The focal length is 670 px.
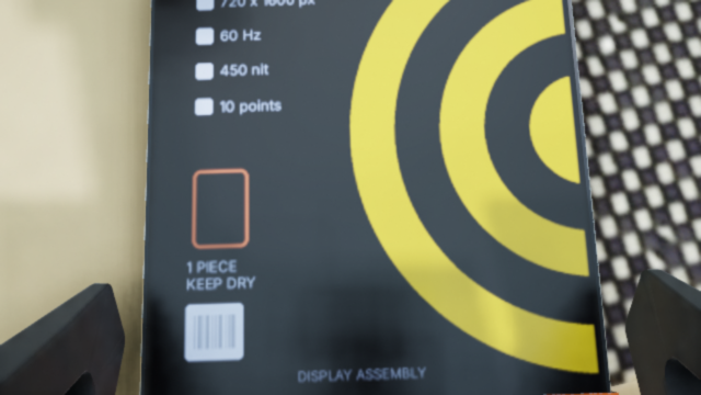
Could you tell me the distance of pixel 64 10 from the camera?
5.89 inches

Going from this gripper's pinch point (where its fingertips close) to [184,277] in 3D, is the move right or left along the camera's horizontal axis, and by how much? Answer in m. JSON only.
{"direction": "left", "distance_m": 0.035}

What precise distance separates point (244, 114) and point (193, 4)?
26 millimetres

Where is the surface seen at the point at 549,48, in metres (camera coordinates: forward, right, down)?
(0.134, 0.040, -0.030)

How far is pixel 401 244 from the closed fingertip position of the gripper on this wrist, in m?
0.01

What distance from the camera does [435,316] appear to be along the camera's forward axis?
4.89 inches

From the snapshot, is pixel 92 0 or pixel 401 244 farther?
pixel 92 0

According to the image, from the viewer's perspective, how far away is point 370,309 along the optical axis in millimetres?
124

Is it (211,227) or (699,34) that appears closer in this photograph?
(211,227)

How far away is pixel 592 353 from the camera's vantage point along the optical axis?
4.83 inches

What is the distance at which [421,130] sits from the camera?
131mm

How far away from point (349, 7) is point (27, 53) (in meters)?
0.07

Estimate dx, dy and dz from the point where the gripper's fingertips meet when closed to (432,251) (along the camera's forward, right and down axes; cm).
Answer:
(1.0, 1.1, -0.8)

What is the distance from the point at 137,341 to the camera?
137 millimetres

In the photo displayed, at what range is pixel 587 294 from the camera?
12.5 cm

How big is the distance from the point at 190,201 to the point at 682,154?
10.4cm

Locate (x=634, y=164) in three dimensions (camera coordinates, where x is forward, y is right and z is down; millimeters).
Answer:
(145, 61, -7)

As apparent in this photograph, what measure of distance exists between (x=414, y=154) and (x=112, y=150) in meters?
0.07

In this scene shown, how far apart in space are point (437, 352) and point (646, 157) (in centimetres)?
6.4

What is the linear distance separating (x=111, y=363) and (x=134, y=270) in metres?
0.03

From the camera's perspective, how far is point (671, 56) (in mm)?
149

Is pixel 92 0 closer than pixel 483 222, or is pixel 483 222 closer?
pixel 483 222

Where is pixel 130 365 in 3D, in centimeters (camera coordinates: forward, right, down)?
(13.6, -4.4, 3.4)

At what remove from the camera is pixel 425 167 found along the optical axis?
13.0 cm
